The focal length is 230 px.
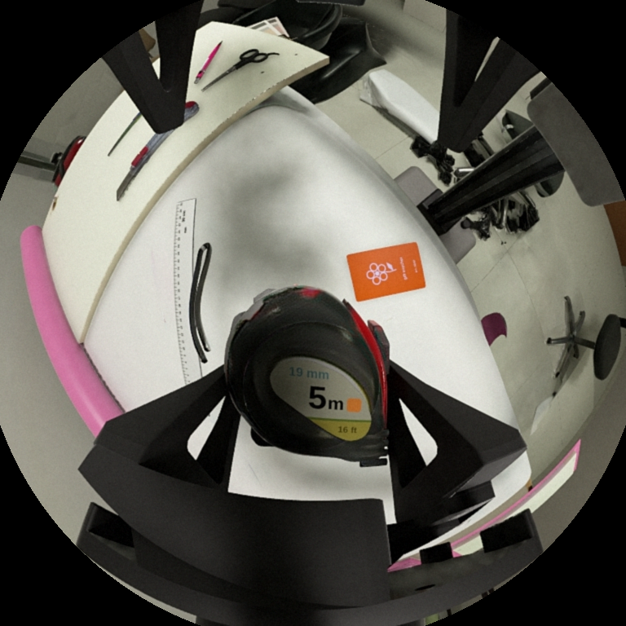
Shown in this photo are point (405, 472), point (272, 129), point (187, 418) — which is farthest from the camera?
point (272, 129)

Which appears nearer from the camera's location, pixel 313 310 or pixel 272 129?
pixel 313 310

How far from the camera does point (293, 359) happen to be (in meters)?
0.079

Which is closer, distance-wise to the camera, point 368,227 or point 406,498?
point 406,498

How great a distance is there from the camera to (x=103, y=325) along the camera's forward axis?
29.7 centimetres

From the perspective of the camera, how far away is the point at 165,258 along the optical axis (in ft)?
0.879

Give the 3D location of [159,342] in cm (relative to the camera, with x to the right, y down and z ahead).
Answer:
(-22.9, 4.4, 28.7)

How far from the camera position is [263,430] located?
0.080m

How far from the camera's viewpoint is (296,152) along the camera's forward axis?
23.6 cm

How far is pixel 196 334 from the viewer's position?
0.125 meters

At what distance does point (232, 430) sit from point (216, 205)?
265 mm

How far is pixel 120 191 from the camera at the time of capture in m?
0.236

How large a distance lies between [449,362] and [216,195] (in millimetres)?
370

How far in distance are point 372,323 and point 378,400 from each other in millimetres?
35

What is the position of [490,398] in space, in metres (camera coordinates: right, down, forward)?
(0.271, 0.131, 0.259)

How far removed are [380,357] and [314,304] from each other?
1.36 inches

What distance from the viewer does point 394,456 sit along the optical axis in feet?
0.270
